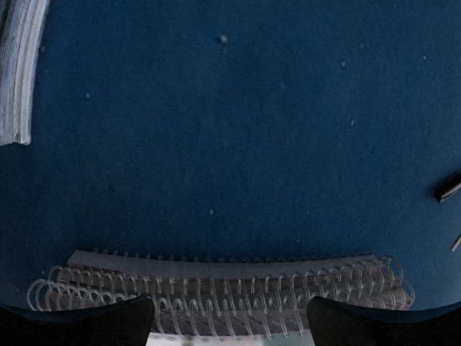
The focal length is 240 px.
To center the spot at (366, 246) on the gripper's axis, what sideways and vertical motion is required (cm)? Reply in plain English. Move 13.4 centimeters right and 4.3 centimeters down.
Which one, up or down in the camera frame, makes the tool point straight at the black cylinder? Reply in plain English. It's up.
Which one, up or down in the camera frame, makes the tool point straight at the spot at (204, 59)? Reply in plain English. It's up.
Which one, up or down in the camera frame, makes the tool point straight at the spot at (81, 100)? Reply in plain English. It's up.
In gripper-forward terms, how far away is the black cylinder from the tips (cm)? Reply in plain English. Roughly 7.7 centimeters ahead of the tips.
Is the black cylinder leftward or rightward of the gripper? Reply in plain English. Right for the black cylinder.
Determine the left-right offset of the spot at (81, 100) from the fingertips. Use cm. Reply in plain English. Something like 10.9 centimeters left.
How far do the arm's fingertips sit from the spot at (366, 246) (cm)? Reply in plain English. Something like 16.4 centimeters.
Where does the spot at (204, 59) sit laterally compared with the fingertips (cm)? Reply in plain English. That's 1.6 centimeters left.
